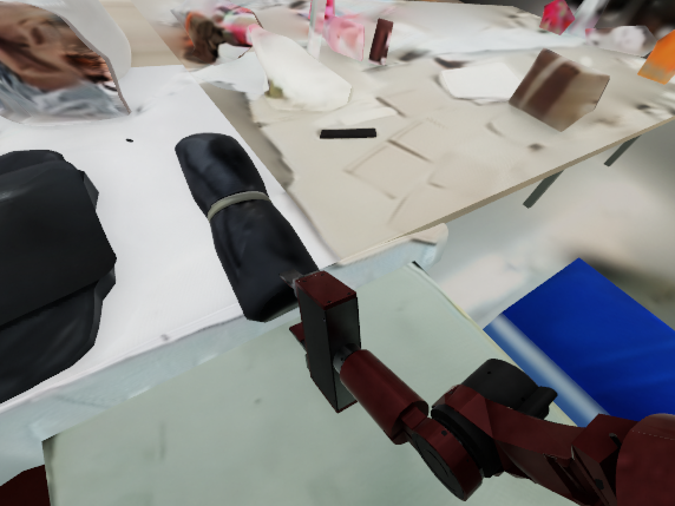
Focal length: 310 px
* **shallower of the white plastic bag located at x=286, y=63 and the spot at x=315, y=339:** The spot at x=315, y=339
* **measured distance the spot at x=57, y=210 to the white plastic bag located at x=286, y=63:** 30.4in
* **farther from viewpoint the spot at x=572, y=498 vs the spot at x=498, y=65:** The spot at x=498, y=65
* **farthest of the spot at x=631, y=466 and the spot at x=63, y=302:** The spot at x=63, y=302
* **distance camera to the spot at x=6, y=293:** 16.5in
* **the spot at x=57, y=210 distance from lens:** 19.6in
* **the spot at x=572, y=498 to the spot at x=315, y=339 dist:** 10.1in
